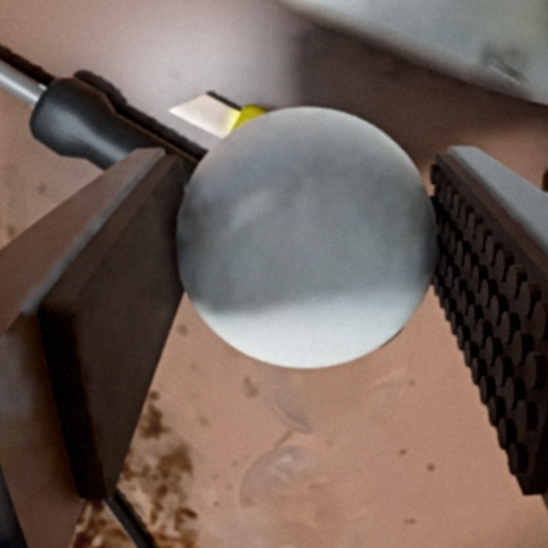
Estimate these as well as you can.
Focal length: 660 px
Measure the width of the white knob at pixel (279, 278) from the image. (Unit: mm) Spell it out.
thirty-six millimetres
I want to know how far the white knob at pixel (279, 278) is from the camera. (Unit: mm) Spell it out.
eighty-nine millimetres
